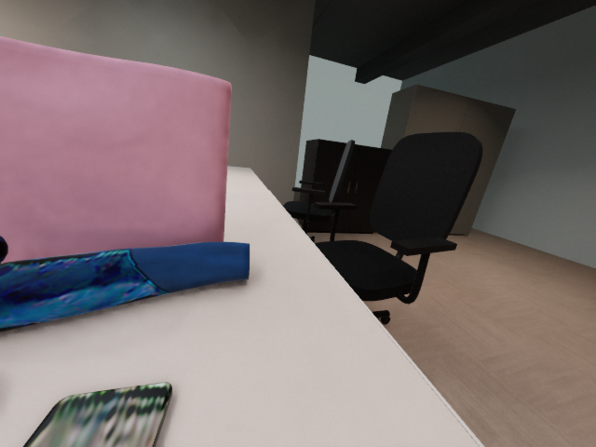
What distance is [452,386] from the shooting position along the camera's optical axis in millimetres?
1002

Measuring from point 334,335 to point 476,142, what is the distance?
3.334ft

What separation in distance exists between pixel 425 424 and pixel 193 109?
1.302ft

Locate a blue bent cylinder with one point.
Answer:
(41, 291)

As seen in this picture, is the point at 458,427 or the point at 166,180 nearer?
the point at 458,427

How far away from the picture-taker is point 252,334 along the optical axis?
0.228 meters

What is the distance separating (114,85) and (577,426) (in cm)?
183.3

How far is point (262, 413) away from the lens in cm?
16.1

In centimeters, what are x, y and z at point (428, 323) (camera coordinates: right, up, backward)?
(85.2, -65.2, -139.6)

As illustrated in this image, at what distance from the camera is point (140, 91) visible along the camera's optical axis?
260 millimetres

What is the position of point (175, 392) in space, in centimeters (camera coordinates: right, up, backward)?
(-9.5, -13.2, -16.7)

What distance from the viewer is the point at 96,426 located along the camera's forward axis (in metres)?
0.135

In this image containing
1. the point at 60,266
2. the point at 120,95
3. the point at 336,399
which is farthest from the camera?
the point at 120,95

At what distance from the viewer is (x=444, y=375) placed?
1.048 metres

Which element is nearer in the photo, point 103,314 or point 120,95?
point 103,314

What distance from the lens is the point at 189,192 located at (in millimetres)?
300

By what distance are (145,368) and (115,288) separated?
95mm

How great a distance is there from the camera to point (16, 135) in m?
0.240
